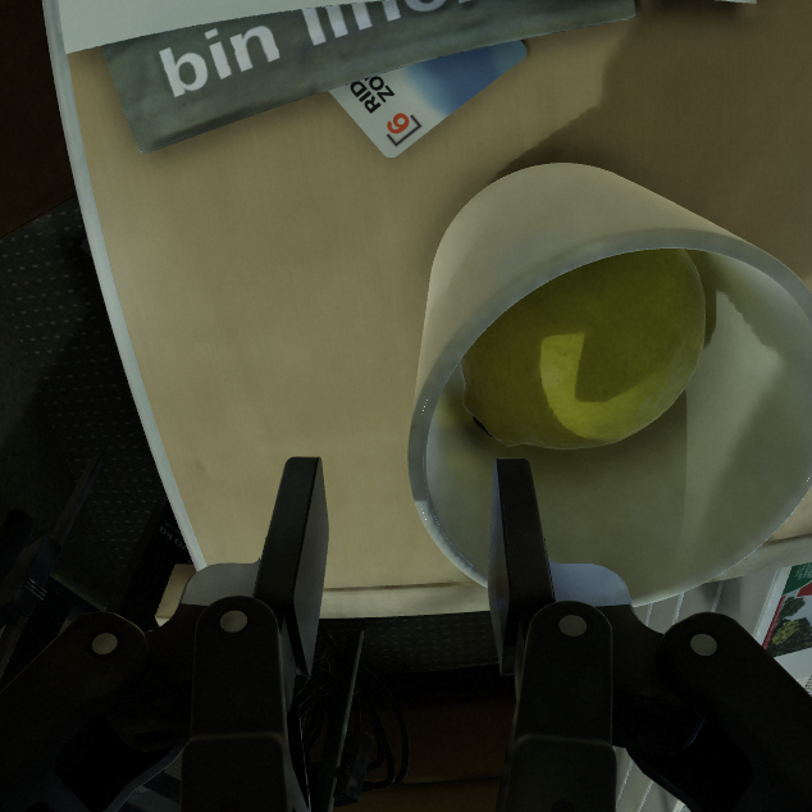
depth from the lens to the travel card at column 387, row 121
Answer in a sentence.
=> The depth is 7.5 inches.
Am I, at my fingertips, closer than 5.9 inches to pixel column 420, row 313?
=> yes
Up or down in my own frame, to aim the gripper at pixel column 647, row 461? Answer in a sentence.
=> In the end effector's frame, the vertical direction toward pixel column 647, row 461 is down.
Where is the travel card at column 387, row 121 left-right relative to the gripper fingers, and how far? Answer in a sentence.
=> I'd say 0.3 inches left.
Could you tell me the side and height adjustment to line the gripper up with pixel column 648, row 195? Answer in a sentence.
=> Move 2.1 inches right and 2.1 inches up to align with pixel column 648, row 195.
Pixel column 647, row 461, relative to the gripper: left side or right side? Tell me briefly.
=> Going by the photo, right.
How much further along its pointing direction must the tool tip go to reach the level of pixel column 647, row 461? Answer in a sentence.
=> It's 1.6 inches.
